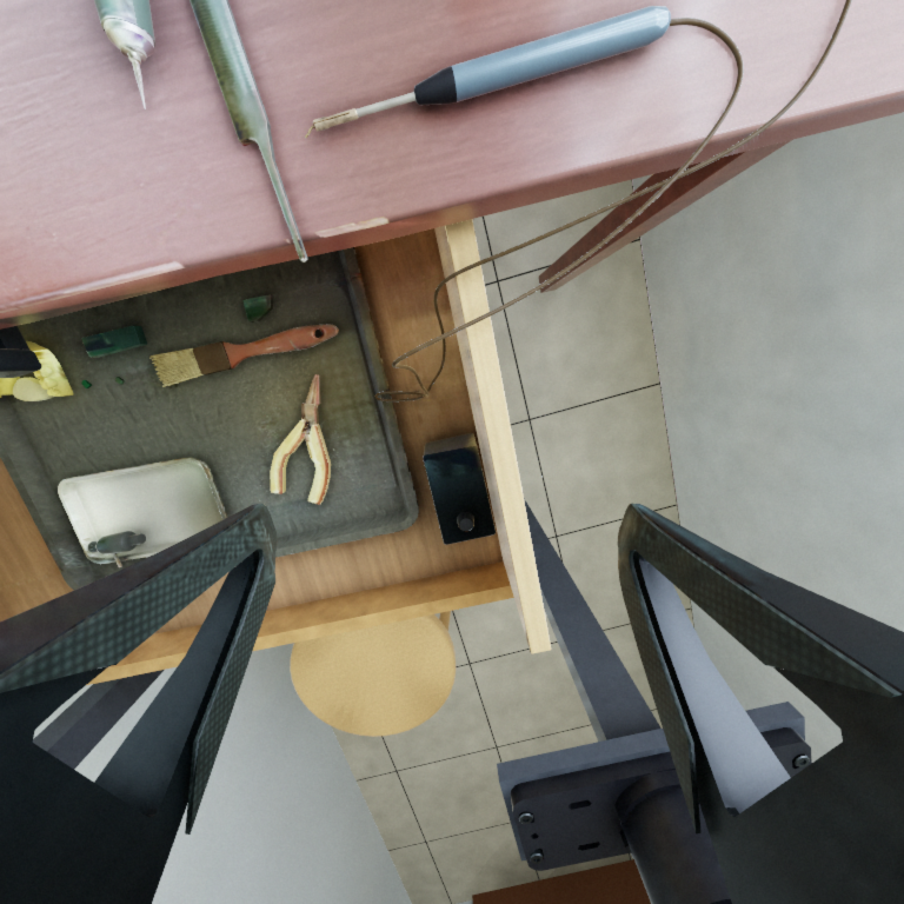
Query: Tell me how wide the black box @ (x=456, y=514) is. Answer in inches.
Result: Around 1.9 inches
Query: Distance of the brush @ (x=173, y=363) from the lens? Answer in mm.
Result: Around 342 millimeters
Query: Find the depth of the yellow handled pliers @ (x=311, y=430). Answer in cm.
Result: Around 35.9 centimeters
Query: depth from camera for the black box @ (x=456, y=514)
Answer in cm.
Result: Around 33.7 centimeters
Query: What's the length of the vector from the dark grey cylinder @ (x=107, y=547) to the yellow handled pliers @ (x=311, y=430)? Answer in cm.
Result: Around 23.6 centimeters
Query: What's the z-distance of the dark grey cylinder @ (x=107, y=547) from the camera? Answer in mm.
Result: Around 368 millimeters
